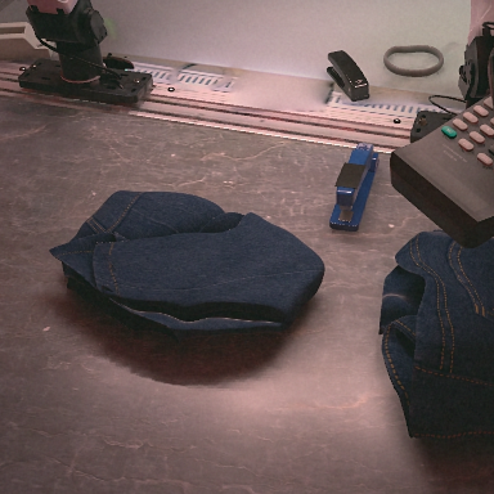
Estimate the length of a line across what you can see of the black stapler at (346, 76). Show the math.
Real size ≈ 4.3 cm
Edges: (337, 84), (358, 67)
Size in the image = sqrt((358 - 337)^2 + (84 - 67)^2) = 27 px
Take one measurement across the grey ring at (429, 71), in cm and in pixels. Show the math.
Real size ≈ 9.4 cm
Edges: (383, 61), (443, 61)
Size in the image = 443 - 383 = 60 px
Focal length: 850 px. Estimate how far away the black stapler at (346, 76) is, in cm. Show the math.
Depth = focal length * real size / size in the image = 850 * 4.3 / 27 = 135.4 cm
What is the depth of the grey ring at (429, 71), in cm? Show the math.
Depth = focal length * real size / size in the image = 850 * 9.4 / 60 = 133.2 cm
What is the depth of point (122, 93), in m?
1.265
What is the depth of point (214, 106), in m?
1.279
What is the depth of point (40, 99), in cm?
130.4
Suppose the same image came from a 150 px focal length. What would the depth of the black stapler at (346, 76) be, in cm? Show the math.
Depth = focal length * real size / size in the image = 150 * 4.3 / 27 = 23.9 cm
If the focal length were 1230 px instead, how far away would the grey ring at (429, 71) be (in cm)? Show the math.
Depth = focal length * real size / size in the image = 1230 * 9.4 / 60 = 192.7 cm
